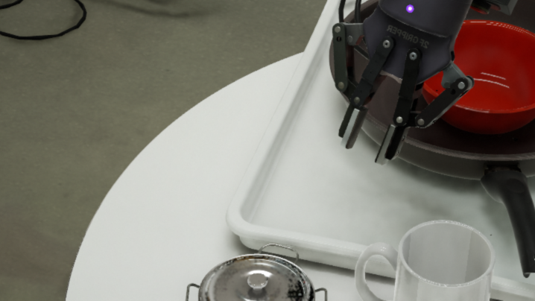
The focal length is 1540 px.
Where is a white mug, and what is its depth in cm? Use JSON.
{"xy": [425, 273], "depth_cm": 136.2}
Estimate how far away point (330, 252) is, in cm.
140.9
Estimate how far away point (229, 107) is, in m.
1.606
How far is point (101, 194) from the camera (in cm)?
254.9
